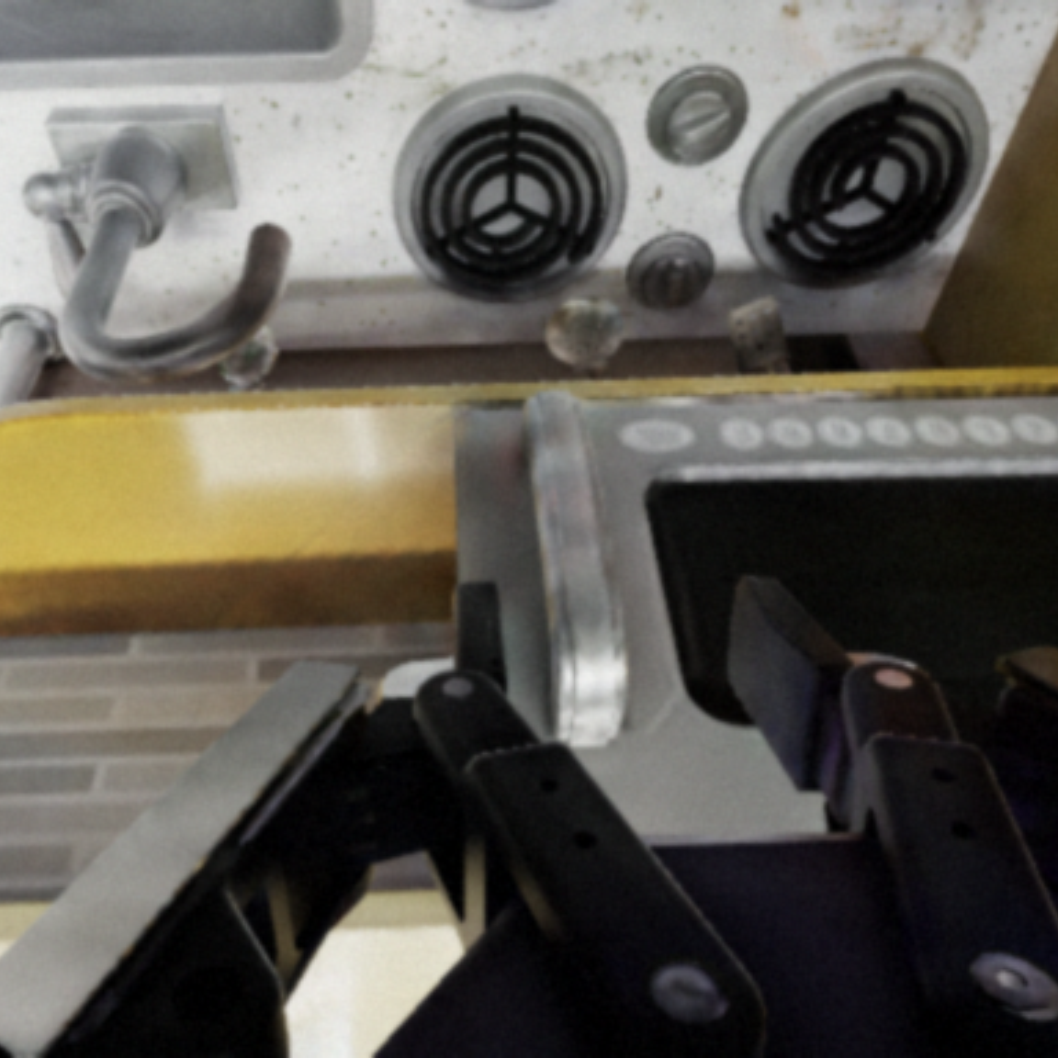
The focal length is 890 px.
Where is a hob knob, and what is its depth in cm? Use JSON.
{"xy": [676, 276], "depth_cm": 53.4}
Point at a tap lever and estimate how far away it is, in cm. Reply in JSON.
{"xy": [53, 202], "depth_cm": 45.7}
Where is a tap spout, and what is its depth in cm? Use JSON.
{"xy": [78, 326], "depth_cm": 37.4}
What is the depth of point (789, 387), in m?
0.313
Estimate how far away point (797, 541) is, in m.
0.278
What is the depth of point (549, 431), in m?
0.254
